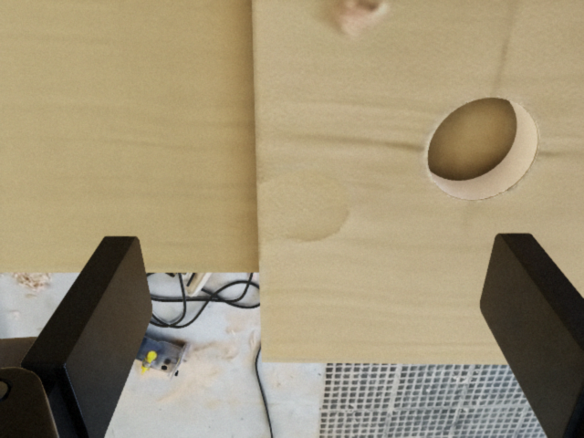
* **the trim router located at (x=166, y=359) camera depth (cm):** 125.7
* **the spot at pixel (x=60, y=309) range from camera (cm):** 8.1
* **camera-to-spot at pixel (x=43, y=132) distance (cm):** 18.2
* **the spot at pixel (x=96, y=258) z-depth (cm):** 9.4
